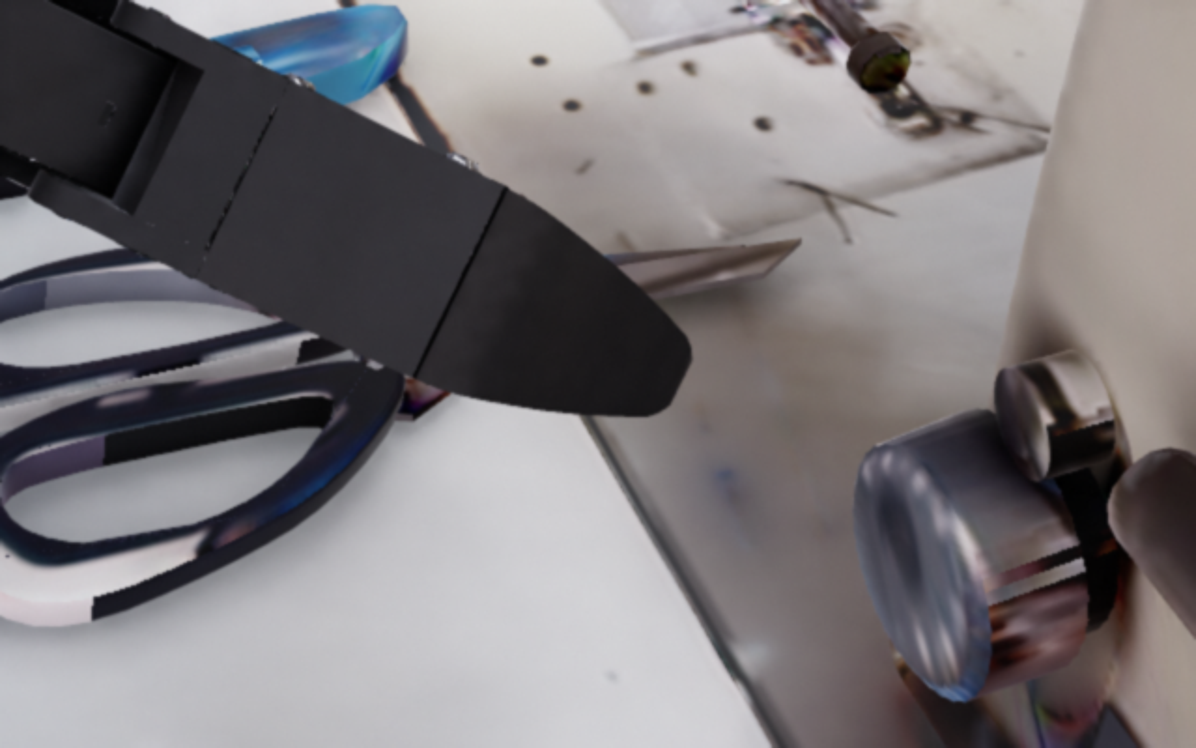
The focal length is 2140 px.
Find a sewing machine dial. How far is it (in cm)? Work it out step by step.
Position in the image: (983, 539)
Edge pixels: (937, 420), (1037, 676)
Size in pixels = √((1037 - 937)² + (676 - 420)²) = 275 px
True size ≈ 3.8 cm
Distance from the camera = focal length × true size / size in pixels = 2140 × 3.8 / 275 = 29.6 cm
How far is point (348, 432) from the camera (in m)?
0.39
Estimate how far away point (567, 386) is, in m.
0.28
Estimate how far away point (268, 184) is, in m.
0.26
